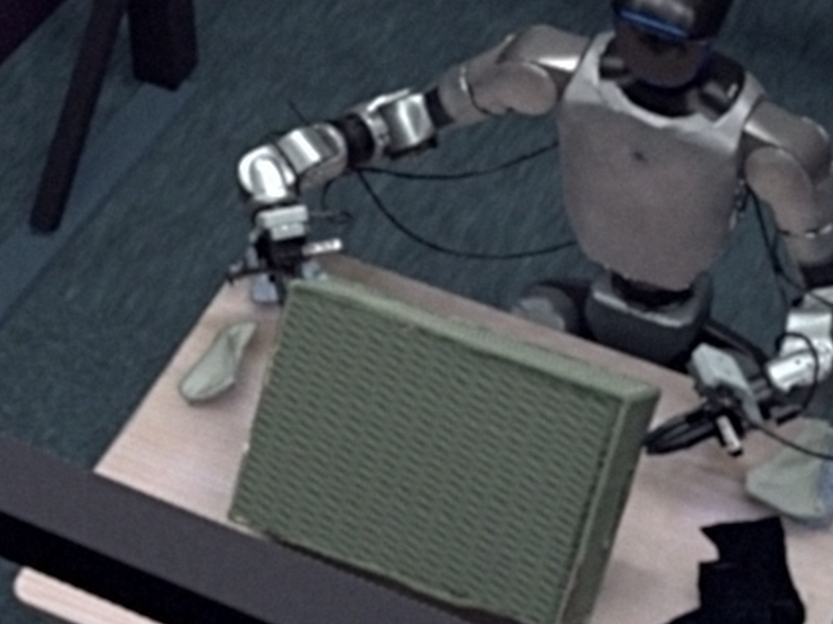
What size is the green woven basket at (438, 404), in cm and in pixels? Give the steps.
True size ≈ 39.3 cm
Opposite edges: (260, 395), (622, 516)
Size in the image = sqrt((622 - 260)^2 + (516 - 395)^2) = 382 px
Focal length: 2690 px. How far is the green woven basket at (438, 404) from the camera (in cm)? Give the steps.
Depth = focal length * true size / size in the image = 2690 * 39.3 / 382 = 276.7 cm
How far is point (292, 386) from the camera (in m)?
2.782
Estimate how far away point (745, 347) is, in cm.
311.8
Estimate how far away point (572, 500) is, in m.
2.682
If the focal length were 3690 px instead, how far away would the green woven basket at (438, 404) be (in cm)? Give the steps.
Depth = focal length * true size / size in the image = 3690 * 39.3 / 382 = 379.6 cm
